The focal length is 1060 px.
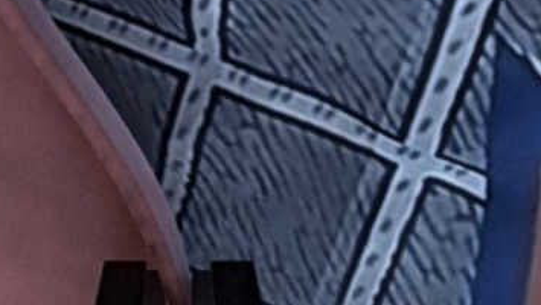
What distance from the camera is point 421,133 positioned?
0.568 ft

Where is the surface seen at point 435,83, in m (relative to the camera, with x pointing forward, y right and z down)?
(0.168, 0.026, -0.011)

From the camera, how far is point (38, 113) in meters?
0.182

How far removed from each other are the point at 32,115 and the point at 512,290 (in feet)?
0.288

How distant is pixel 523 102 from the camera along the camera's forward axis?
0.535ft

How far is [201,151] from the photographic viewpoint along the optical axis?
0.193 metres

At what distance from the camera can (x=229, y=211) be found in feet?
0.648

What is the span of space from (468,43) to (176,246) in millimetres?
53

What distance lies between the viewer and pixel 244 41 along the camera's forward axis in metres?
0.179

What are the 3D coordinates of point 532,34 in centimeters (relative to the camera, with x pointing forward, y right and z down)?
(15.6, 3.7, -1.7)

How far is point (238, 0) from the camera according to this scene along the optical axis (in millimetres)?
172

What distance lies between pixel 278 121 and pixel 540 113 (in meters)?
0.046

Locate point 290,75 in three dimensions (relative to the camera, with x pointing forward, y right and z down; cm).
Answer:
(18.1, 0.3, -1.3)

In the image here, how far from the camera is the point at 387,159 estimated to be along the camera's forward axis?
0.182 m

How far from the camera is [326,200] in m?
0.188
